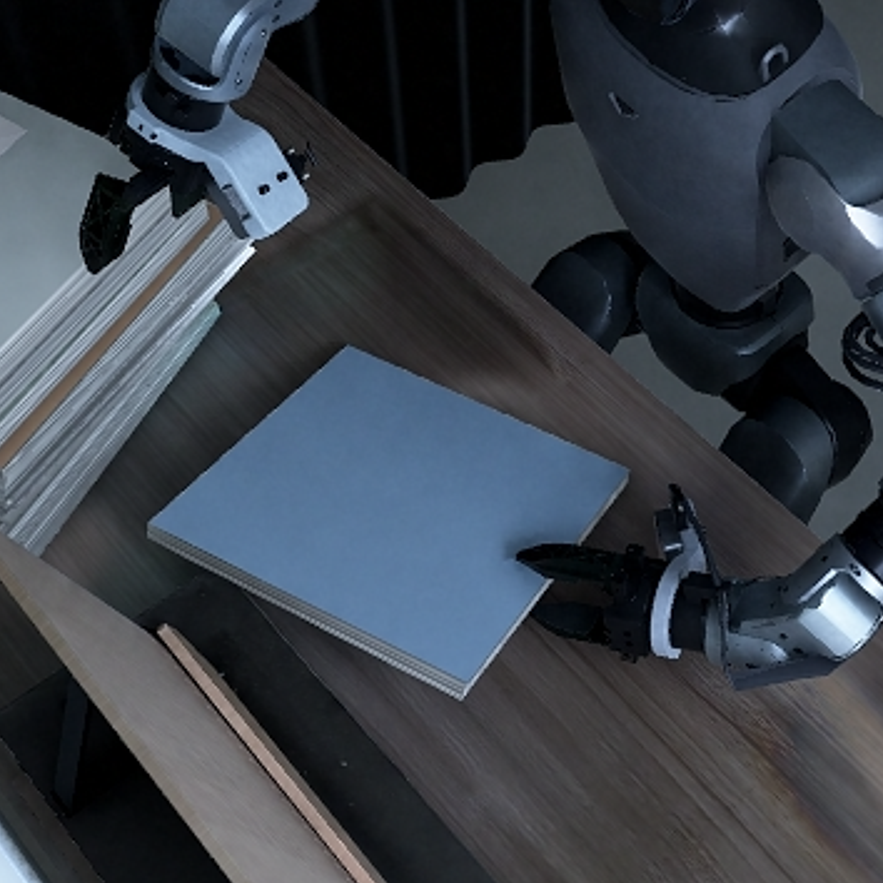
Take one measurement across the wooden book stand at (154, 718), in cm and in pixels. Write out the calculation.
Actual size ≈ 12.8 cm
Edges: (54, 797), (219, 668)
Size in the image = sqrt((219 - 54)^2 + (797 - 668)^2) = 209 px
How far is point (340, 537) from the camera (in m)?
1.098
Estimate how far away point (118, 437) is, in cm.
123.0
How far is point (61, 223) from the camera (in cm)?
107.1
